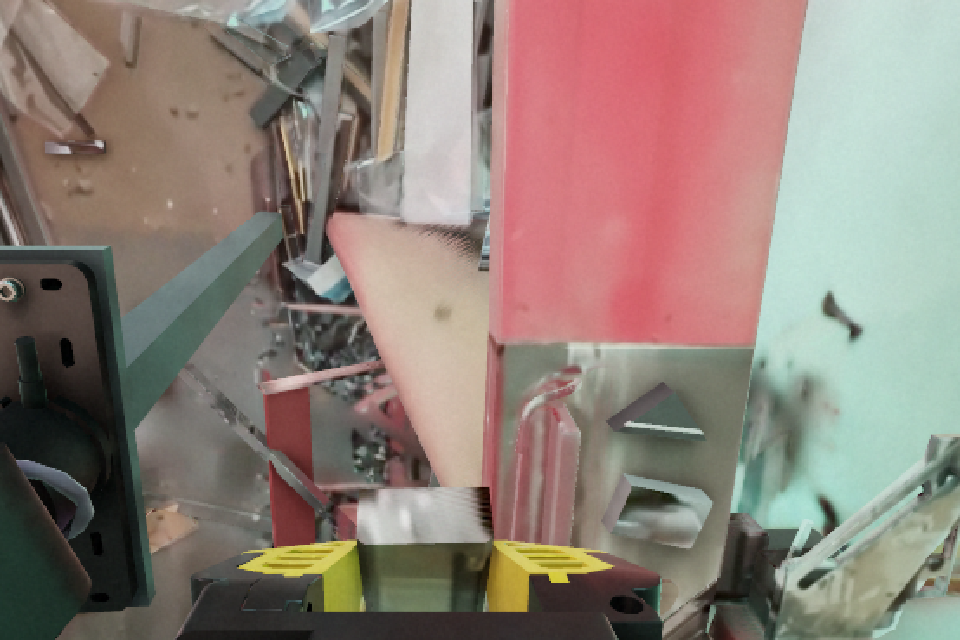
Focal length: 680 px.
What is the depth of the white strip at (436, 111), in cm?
104.6
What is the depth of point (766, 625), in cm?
42.3
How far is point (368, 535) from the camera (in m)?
0.176
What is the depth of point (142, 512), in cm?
39.0
